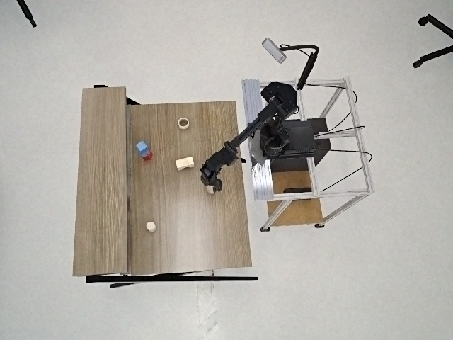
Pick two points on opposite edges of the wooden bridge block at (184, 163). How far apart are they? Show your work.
True size ≈ 6.2 cm
Opposite edges: (176, 165), (193, 161)
Size in pixels = √((193 − 176)² + (165 − 161)²) = 17 px
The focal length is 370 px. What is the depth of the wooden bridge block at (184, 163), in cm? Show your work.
Depth = focal length × true size ÷ size in pixels = 370 × 6.2 ÷ 17 = 134.9 cm
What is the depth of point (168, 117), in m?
1.422
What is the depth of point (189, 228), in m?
1.285
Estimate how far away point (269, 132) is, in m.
1.297
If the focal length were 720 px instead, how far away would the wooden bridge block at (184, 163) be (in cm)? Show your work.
Depth = focal length × true size ÷ size in pixels = 720 × 6.2 ÷ 17 = 262.6 cm
